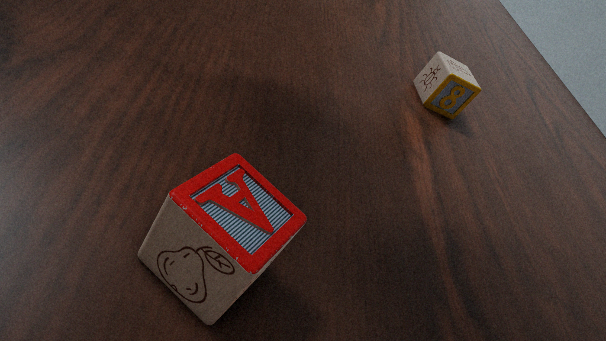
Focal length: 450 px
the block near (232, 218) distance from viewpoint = 11.9 centimeters
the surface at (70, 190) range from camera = 13.4 centimeters
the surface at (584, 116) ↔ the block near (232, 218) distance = 60.7 centimeters
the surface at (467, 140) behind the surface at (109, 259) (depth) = 19.6 centimeters
